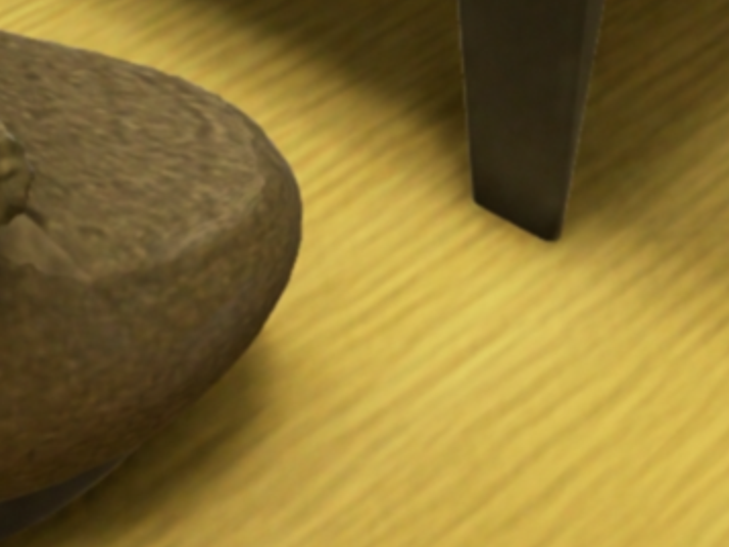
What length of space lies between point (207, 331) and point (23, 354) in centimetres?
3.4

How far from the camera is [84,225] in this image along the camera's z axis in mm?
438

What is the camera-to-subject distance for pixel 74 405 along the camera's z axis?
0.44m

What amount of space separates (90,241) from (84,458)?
3.5cm

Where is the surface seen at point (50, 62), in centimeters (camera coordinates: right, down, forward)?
(-5.3, -3.5, 46.7)

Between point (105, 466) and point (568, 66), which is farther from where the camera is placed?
point (568, 66)

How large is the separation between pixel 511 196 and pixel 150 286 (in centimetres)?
13.3

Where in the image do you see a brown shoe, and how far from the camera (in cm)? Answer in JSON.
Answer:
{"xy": [5, 311], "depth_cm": 42.9}

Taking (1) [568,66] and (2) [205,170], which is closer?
(2) [205,170]

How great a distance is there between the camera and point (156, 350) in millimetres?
445

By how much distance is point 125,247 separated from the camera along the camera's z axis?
17.37 inches

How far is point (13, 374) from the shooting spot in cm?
43.0

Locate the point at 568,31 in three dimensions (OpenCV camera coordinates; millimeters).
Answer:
(39, -46, 537)

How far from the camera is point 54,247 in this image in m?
0.43

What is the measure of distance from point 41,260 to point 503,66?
144mm

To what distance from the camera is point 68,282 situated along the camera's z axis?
0.43 metres

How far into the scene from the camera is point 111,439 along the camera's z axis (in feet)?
1.46
